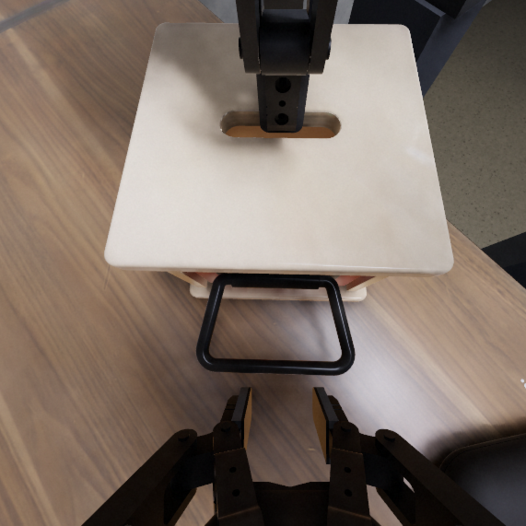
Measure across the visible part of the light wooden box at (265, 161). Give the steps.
Actual size: about 14.7 cm
Edges: (125, 161), (434, 163)
Size in the image = sqrt((434 - 125)^2 + (163 - 161)^2) = 309 px
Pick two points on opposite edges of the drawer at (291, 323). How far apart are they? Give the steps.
Actual size: about 9.3 cm
Edges: (201, 322), (349, 325)
Size in the image = sqrt((349 - 201)^2 + (325 - 322)^2) = 148 px
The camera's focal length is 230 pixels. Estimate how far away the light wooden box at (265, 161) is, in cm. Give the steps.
Depth = focal length * actual size / size in the image = 230 * 14.7 / 309 = 10.9 cm
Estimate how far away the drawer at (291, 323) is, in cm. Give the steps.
Depth = focal length * actual size / size in the image = 230 * 9.3 / 148 = 14.5 cm
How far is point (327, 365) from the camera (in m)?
0.15
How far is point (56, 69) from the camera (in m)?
0.28
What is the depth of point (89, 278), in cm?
21.1
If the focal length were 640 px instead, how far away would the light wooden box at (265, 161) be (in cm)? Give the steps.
Depth = focal length * actual size / size in the image = 640 * 14.7 / 309 = 30.4 cm
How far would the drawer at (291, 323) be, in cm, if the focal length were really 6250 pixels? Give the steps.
Depth = focal length * actual size / size in the image = 6250 * 9.3 / 148 = 392.7 cm
